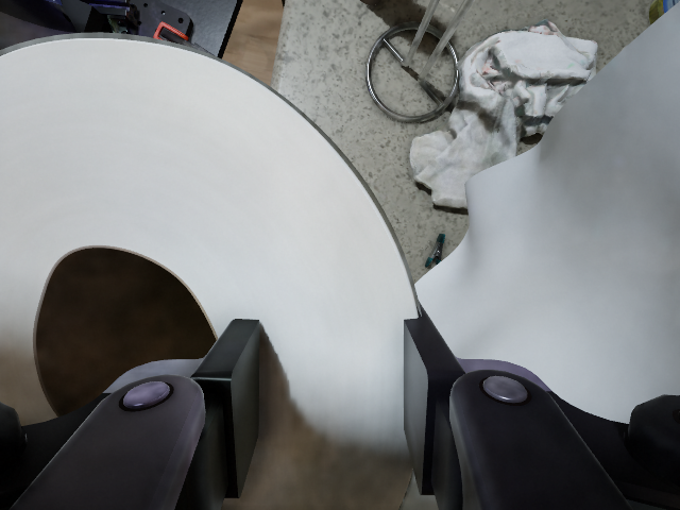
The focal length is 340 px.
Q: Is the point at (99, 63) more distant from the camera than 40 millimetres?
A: Yes
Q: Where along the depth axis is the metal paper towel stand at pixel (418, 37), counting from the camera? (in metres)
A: 0.406 metres from the camera.
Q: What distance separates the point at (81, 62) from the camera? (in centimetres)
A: Approximately 6.2 centimetres.
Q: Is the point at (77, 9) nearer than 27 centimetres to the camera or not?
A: No
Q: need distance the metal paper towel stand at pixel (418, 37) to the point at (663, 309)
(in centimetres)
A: ~41.3 centimetres
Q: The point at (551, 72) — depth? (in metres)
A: 0.436 metres, roughly.
